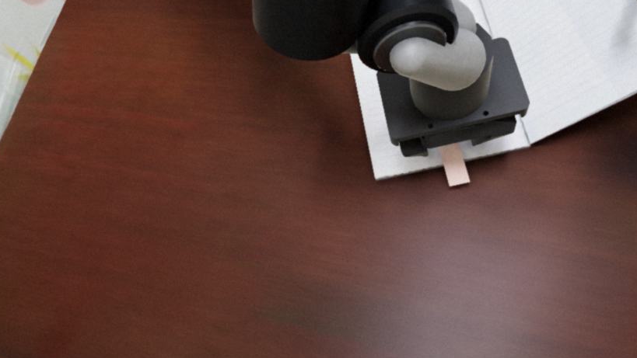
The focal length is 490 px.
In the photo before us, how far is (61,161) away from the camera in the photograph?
584 mm

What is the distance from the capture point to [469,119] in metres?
0.36

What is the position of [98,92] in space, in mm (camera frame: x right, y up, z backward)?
(-278, 109, -610)

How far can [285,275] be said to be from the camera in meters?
0.47

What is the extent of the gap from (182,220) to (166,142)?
100mm

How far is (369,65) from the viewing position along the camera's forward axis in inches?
11.61

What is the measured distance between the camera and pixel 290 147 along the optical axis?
0.52m

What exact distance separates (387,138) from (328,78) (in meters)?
0.10

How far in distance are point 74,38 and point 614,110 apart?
64.6 centimetres

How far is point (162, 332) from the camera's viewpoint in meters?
0.47

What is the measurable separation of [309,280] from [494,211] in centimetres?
18.0

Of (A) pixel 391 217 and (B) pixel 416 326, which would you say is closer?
(B) pixel 416 326

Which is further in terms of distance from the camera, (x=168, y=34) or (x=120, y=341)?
(x=168, y=34)

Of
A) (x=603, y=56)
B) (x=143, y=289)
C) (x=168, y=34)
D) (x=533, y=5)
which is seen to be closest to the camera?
(x=603, y=56)

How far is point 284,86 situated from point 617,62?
31.4cm

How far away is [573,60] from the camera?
426 mm

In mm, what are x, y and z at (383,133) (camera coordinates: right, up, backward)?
(65, 45, -486)

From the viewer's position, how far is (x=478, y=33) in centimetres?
33.5

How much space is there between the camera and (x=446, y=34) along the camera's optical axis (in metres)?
0.28

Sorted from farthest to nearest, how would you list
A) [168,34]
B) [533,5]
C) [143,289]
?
[168,34] > [143,289] > [533,5]

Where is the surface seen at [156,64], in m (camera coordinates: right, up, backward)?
(-0.201, 0.142, -0.604)

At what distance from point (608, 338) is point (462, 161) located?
7.27 inches
